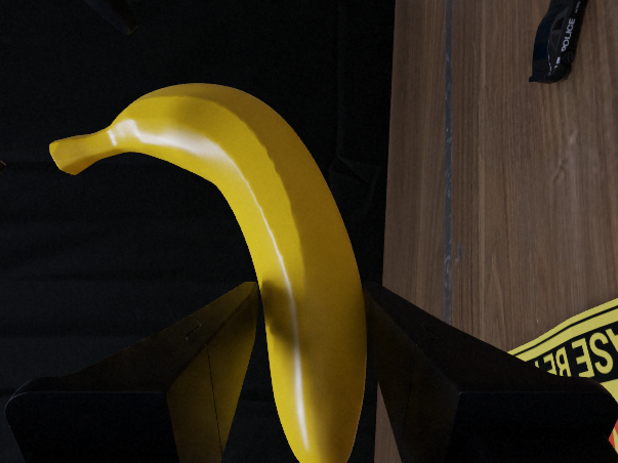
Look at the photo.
does the black toy car at [545, 71] exceed 200 millimetres in distance from the camera

yes

Seen from the camera, which is farther off, the point at [232, 297] or the point at [45, 279]?

the point at [45, 279]

Give an estimate of the distance between the point at [212, 218] and the yellow toy banana at [322, 346]. Report lengths in millimetres.

approximately 652 millimetres

Does the yellow toy banana at [322, 346] sit beyond the 300 millimetres mark from the camera?

no

